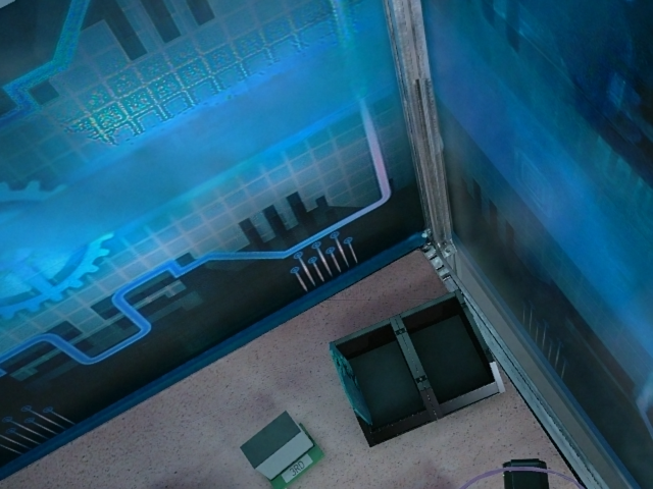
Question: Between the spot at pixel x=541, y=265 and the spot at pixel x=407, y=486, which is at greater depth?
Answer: The spot at pixel x=407, y=486

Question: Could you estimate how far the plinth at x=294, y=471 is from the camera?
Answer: About 123.0 cm

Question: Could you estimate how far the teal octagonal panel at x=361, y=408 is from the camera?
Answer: About 119.2 cm

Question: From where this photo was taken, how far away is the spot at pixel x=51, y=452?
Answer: About 135.1 cm

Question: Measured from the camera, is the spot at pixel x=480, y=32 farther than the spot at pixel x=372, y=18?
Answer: No

